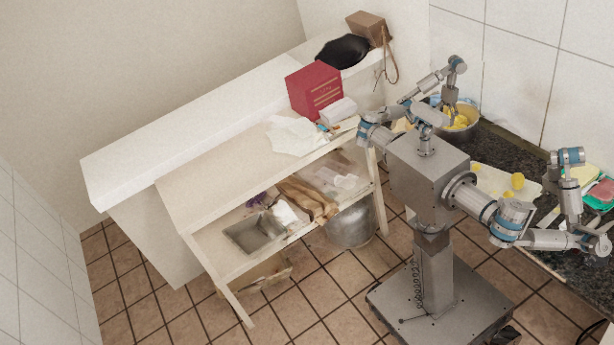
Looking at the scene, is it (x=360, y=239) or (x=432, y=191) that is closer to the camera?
(x=432, y=191)

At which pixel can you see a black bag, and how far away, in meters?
[345,45], 2.756 meters

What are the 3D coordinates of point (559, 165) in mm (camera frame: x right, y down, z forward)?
(913, -26, 1549)

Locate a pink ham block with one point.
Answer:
(603, 193)

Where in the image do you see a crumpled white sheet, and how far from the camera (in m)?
(307,137), 2.370 m

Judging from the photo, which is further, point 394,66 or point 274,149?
point 394,66

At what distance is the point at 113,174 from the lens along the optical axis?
2547 millimetres

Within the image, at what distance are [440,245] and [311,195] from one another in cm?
97.9

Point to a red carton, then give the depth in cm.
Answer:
(310, 87), 239.5 cm

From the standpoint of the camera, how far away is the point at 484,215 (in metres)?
1.453

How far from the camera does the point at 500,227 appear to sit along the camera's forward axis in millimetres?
1400

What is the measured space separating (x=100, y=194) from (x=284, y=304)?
139.9cm

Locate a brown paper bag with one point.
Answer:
(325, 207)

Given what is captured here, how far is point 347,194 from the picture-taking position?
2.745 metres

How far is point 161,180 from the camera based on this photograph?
2502 mm

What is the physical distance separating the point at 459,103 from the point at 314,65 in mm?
865

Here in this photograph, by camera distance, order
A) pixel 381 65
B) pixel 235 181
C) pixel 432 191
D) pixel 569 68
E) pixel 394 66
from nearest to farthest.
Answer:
pixel 432 191, pixel 569 68, pixel 235 181, pixel 394 66, pixel 381 65

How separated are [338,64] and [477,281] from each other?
60.67 inches

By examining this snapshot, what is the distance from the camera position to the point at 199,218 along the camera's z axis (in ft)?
7.243

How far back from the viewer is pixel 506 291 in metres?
2.671

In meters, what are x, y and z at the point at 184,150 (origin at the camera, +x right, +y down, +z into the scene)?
(-0.727, -0.128, 2.549)

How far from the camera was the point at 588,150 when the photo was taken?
1976mm
